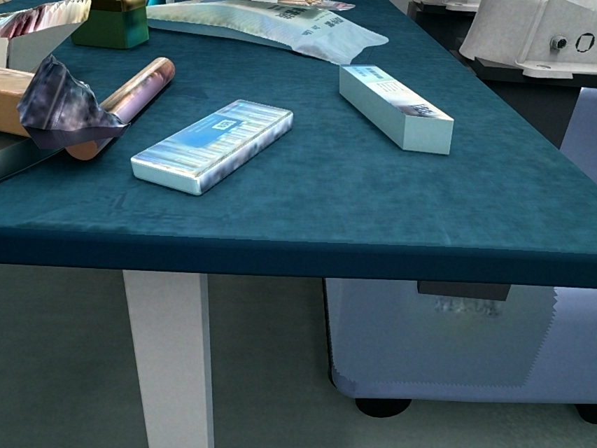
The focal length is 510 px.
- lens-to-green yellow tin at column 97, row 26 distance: 60.7 centimeters.
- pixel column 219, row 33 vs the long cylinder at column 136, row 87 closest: The long cylinder at column 136, row 87.
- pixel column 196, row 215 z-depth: 30.4 centimeters.
